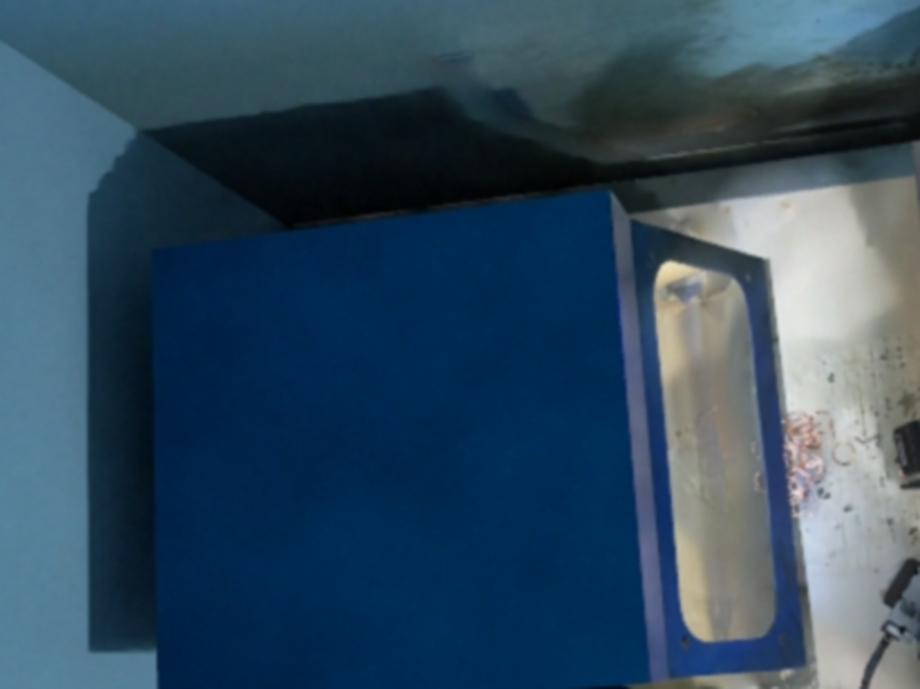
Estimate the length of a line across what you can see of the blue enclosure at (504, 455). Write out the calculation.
Actual size ≈ 47.7 cm
Endpoints: (154, 483), (785, 434)
Size in the image = √((785 - 154)² + (483 - 434)²) = 633 px
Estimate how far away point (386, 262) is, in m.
1.076
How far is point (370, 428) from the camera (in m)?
1.052
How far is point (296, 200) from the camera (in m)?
1.541
